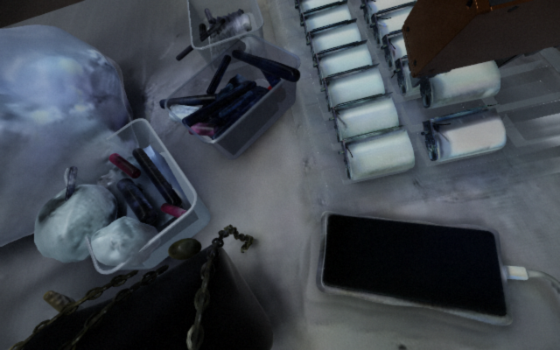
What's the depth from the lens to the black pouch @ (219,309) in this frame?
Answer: 17.2 cm
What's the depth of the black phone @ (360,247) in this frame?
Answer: 25.1 cm
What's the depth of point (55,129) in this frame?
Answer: 30.0 cm
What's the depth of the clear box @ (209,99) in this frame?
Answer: 33.8 cm
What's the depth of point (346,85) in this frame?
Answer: 32.7 cm
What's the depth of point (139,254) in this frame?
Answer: 24.9 cm
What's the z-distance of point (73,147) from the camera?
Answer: 30.8 cm
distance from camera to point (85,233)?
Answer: 26.6 cm
